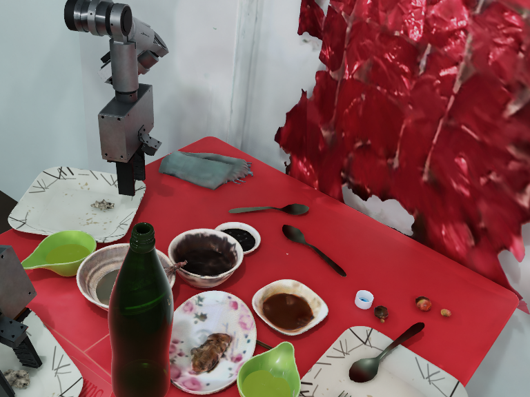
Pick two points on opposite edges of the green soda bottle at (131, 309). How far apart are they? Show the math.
True span ≈ 7.7 cm
Edges: (108, 309), (173, 309)
Span in pixels = 173 - 108 = 65 px
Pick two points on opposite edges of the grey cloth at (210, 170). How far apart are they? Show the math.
True span ≈ 18.0 cm
Edges: (161, 161), (243, 177)
Span in pixels = √((243 - 161)² + (177 - 161)²) = 84 px
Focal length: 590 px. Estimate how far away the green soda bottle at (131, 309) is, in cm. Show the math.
Depth = focal length × true span / span in pixels = 590 × 7.7 / 65 = 69.9 cm
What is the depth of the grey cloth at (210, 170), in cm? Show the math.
Depth = focal length × true span / span in pixels = 590 × 18.0 / 84 = 126.4 cm
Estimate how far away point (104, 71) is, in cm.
117.5
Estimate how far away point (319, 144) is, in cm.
124.2
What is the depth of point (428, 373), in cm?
89.1
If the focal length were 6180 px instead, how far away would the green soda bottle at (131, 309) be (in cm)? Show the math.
Depth = focal length × true span / span in pixels = 6180 × 7.7 / 65 = 732.1 cm
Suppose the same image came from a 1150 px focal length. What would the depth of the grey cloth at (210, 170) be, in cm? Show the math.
Depth = focal length × true span / span in pixels = 1150 × 18.0 / 84 = 246.4 cm
